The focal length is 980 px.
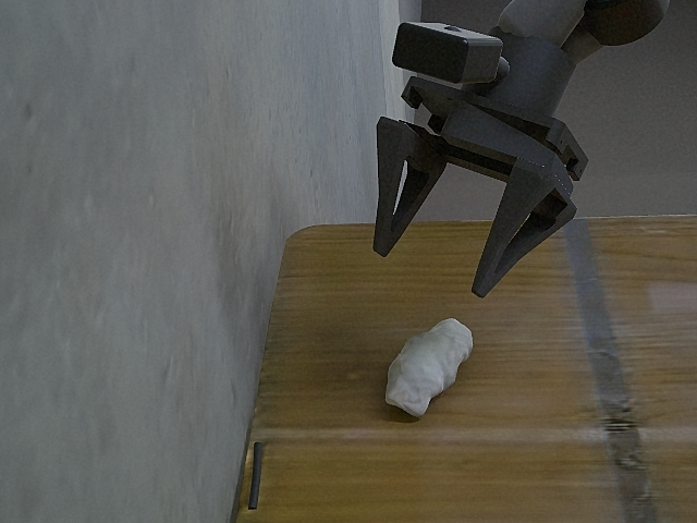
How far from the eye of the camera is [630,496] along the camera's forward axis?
553 mm

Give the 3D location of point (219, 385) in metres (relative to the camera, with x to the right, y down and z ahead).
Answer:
(-0.073, 0.070, 0.557)

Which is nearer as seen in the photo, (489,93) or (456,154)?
(489,93)

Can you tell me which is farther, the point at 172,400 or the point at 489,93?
the point at 489,93

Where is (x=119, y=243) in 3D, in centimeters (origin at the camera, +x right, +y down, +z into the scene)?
(-9.4, -0.7, 40.3)

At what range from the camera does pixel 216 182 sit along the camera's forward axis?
55.8 cm

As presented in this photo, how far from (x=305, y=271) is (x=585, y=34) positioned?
271mm

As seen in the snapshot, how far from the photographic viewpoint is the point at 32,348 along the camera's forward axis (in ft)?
1.056

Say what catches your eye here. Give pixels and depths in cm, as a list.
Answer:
- white crumpled tissue [412, 379]: 60.4 cm

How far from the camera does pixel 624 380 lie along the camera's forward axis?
621 millimetres

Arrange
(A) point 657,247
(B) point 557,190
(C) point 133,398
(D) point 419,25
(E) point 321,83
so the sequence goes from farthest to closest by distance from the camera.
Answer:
1. (E) point 321,83
2. (A) point 657,247
3. (B) point 557,190
4. (D) point 419,25
5. (C) point 133,398

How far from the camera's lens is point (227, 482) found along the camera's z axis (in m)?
0.570

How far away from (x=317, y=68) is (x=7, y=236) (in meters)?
0.663

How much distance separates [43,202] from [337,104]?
76.4cm

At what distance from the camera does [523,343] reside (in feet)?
2.146

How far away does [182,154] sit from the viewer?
19.45 inches

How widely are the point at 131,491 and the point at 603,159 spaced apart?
2084 millimetres

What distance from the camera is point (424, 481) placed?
0.573 metres
